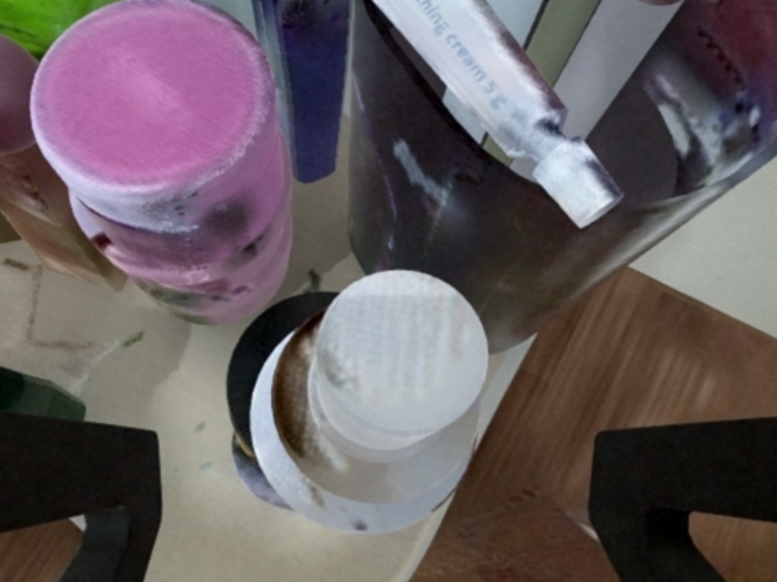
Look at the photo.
> Still short of the small white tube at 471,50 after the jaws advance 0.8 inches straight ahead?
A: No
B: Yes
B: Yes
> So is point 112,116 left of the fingers, or right of them?
A: right
B: left
B: left
> Gripper vs the small white tube at 471,50 in the camera picture: move up or move down to point straight at it?
A: up
B: down
A: up
> How far forward is point 112,116, measured from the fingertips along where the gripper points?
A: 4.5 inches
B: 2.8 inches
B: 2.8 inches
> Is the small white tube at 471,50 on the gripper's right or left side?
A: right
B: left
A: right
